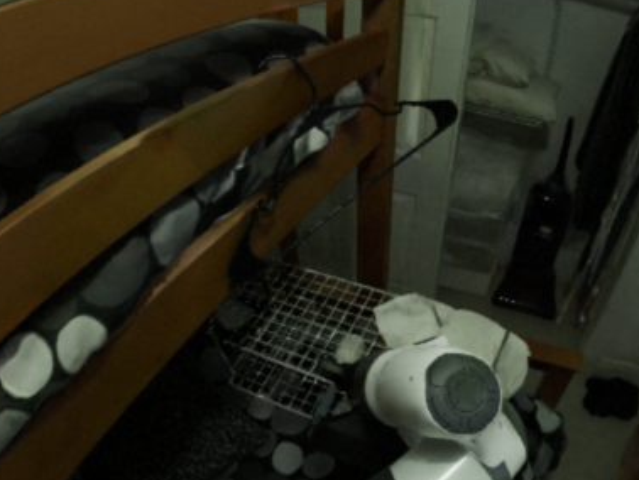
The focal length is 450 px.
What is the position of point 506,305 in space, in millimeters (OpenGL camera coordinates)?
(1046, -371, -2387)

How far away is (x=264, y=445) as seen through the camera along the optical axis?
104.7 centimetres

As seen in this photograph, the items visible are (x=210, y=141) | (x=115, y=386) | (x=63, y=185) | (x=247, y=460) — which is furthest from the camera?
(x=247, y=460)

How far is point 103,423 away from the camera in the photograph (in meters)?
0.418

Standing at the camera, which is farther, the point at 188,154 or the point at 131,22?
the point at 188,154

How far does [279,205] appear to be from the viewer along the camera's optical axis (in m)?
0.646

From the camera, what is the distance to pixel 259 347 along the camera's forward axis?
1.280 meters

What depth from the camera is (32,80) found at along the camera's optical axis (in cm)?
27.4

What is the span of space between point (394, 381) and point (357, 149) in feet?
1.798

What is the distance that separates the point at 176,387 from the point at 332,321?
0.505 metres

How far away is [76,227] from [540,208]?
229.8cm

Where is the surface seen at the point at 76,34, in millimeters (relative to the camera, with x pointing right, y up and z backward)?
(-192, 153, -293)

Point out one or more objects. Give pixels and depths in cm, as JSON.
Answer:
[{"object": "black hanger", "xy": [244, 257], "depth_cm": 57.4}, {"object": "vacuum cleaner", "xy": [543, 203], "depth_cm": 217.5}]

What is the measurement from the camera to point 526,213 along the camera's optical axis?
7.431 ft

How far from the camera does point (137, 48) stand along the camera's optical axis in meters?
0.350

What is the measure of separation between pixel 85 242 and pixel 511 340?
766 millimetres

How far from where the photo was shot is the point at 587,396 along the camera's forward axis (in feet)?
6.029

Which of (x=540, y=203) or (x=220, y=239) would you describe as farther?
(x=540, y=203)
